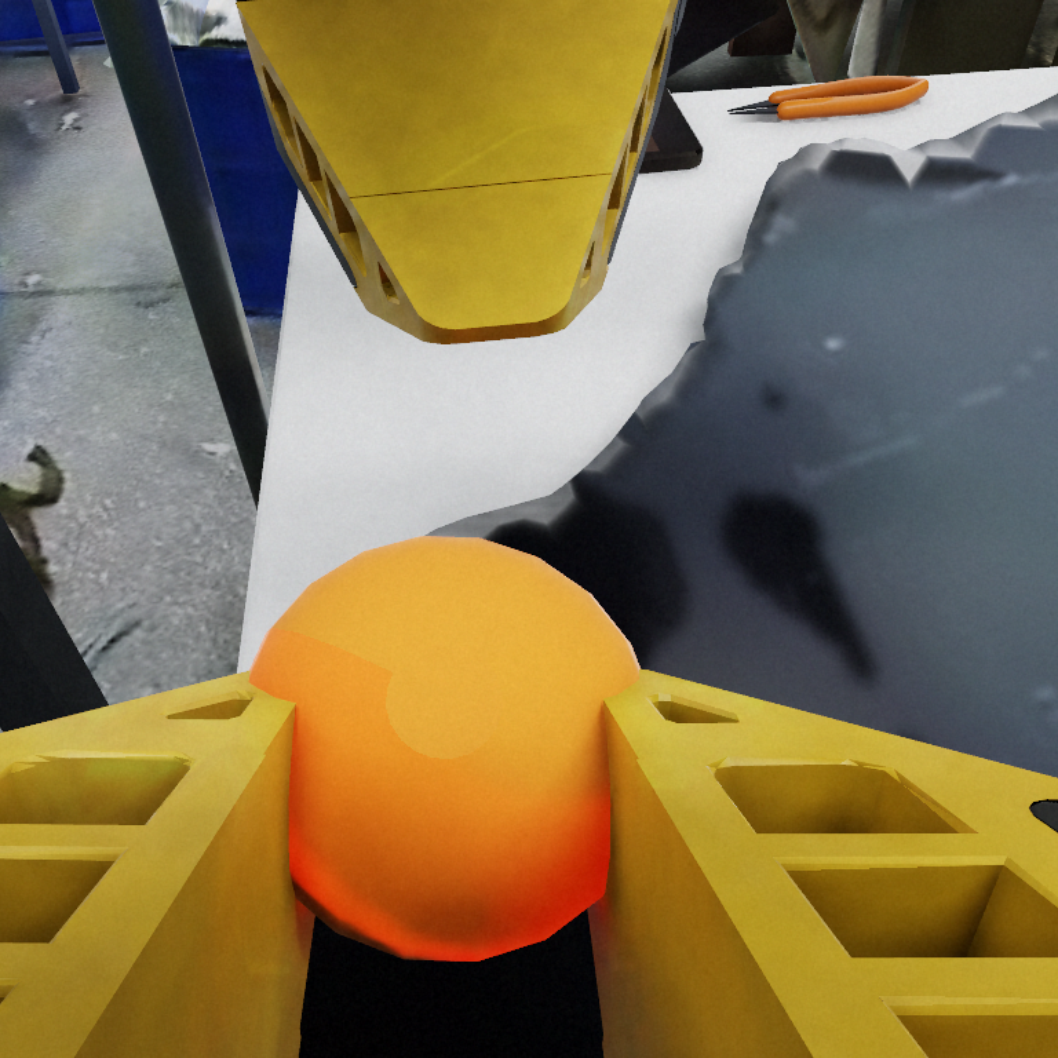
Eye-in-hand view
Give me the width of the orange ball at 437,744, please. 23 mm
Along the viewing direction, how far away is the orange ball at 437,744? 66 mm
